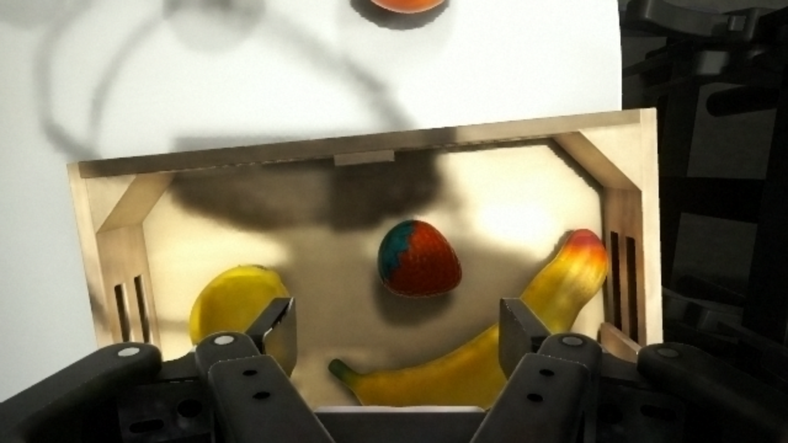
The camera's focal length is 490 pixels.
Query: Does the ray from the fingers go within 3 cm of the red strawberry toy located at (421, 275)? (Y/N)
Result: Y
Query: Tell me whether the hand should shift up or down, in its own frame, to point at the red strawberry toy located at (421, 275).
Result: down
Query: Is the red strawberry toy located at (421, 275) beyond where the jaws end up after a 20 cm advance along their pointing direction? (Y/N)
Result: N
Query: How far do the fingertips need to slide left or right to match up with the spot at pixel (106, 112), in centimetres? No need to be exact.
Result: left 18 cm
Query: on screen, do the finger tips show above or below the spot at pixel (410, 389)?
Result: above
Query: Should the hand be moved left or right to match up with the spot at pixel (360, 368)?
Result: left
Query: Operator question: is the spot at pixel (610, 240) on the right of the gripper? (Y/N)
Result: Y
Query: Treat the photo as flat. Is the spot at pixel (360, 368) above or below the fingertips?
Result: below
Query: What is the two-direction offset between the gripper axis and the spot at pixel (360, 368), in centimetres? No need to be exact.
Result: left 2 cm, down 8 cm
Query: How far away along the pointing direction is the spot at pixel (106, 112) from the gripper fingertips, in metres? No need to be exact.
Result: approx. 0.15 m
